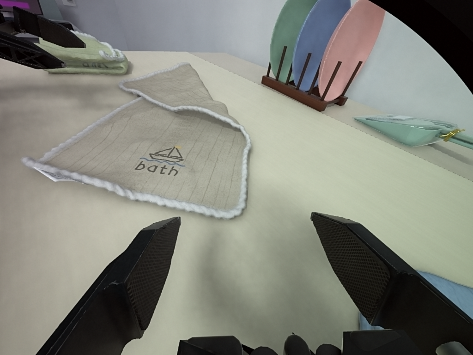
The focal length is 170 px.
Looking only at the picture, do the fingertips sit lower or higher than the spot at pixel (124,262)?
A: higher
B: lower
A
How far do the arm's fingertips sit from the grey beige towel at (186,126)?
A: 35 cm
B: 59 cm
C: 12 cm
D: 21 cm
D
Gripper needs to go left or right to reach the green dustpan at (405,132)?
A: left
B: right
B
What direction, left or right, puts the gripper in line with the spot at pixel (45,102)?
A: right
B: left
B
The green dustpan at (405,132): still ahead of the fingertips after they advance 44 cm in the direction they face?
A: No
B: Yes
A
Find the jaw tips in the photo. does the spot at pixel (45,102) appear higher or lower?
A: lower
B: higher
B
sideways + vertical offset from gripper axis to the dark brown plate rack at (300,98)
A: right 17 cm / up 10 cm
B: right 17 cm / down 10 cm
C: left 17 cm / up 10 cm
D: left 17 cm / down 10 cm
A
